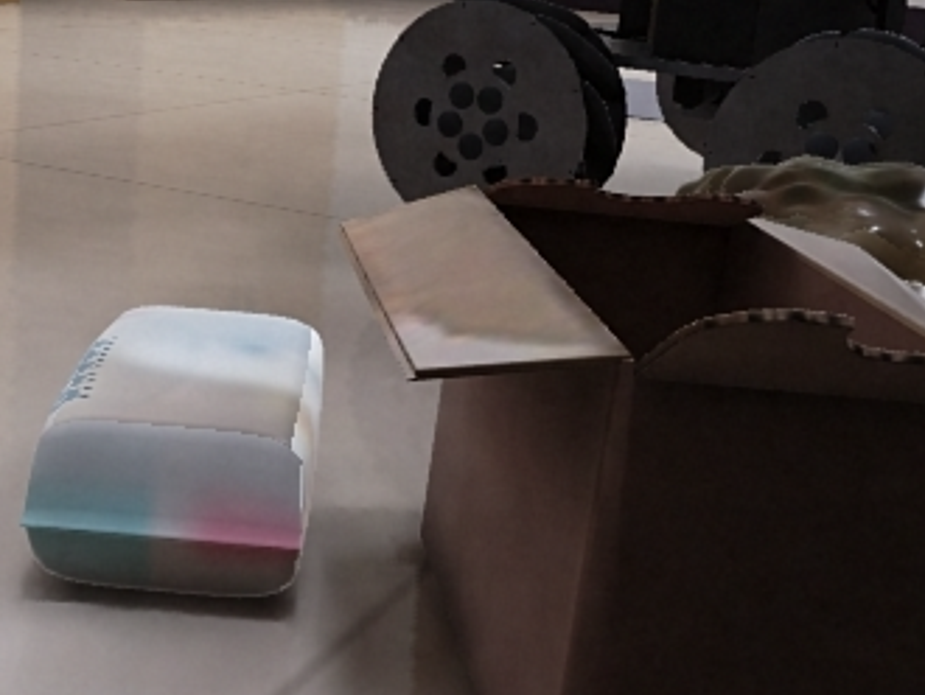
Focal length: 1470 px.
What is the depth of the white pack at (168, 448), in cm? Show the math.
Physical size ≈ 9.8 cm
Edge pixels: (39, 435), (316, 463)
Size in the image = √((316 − 39)² + (463 − 435)²) = 278 px
Distance from the camera = focal length × physical size ÷ size in the image = 1470 × 9.8 ÷ 278 = 51.8 cm
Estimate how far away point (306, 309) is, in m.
0.935
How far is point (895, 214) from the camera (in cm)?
72.2
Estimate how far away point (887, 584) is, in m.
0.382
